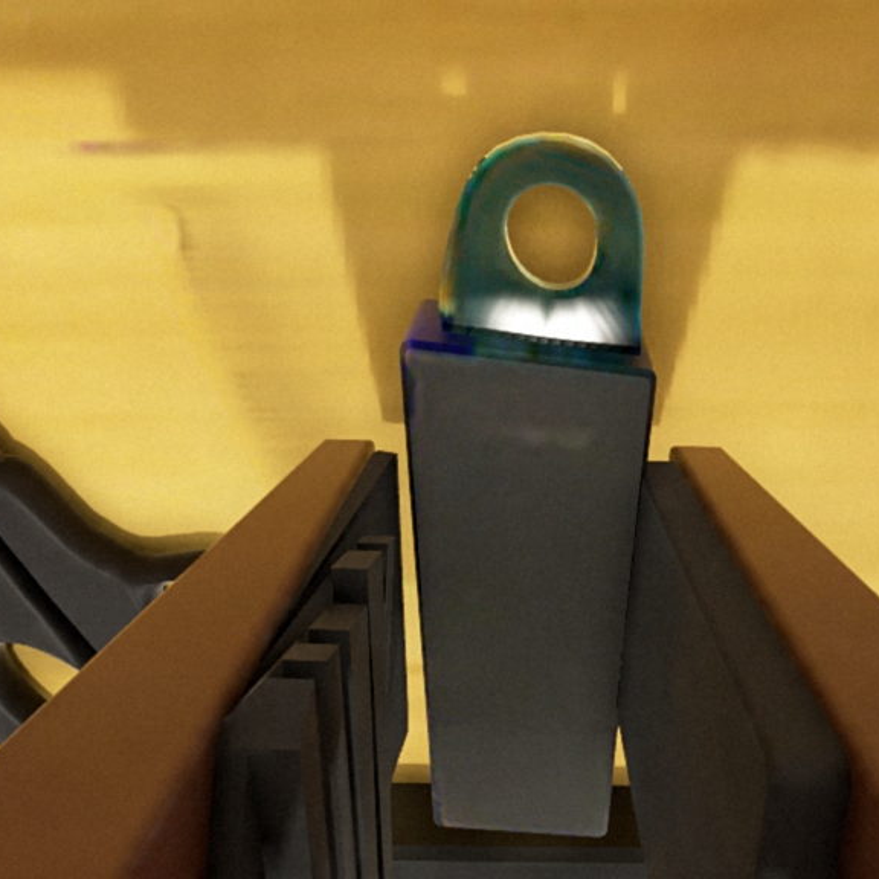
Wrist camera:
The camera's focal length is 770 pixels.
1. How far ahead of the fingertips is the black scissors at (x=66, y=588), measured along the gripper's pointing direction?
3 centimeters
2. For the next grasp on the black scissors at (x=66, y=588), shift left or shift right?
left
